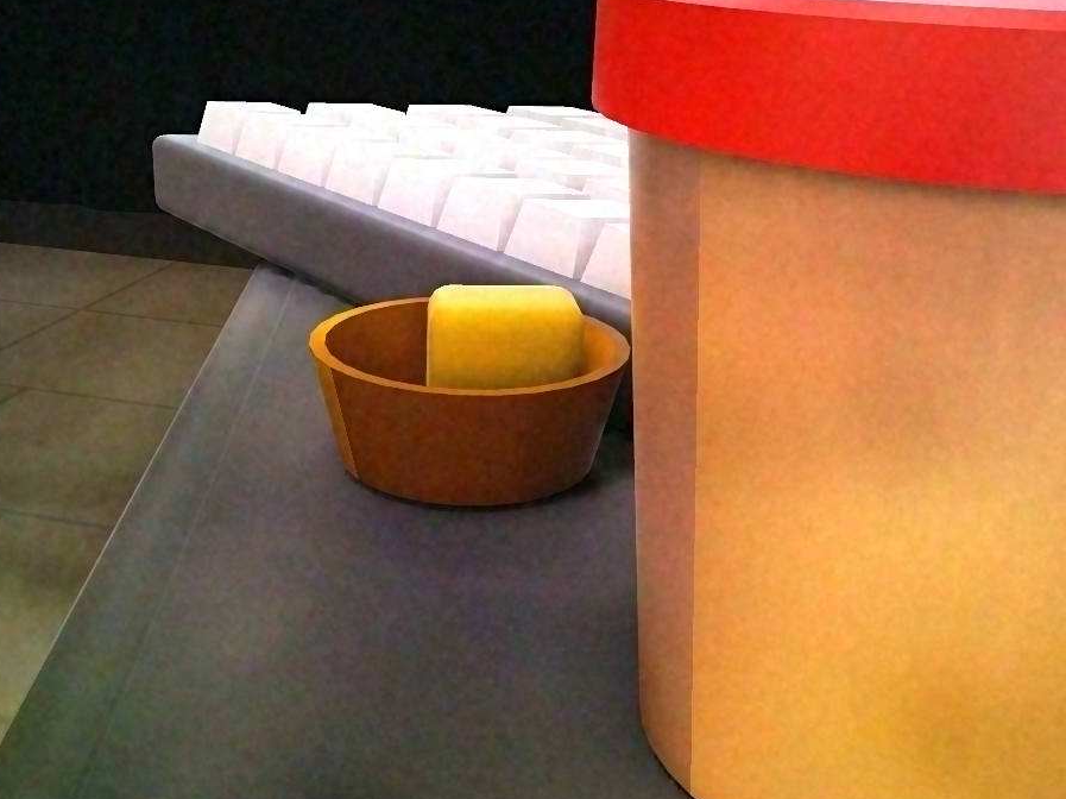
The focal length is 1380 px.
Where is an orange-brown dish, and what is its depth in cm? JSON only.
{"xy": [508, 436], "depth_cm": 16.5}
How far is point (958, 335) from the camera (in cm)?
8.8
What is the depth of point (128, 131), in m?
1.385
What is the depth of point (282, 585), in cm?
15.2
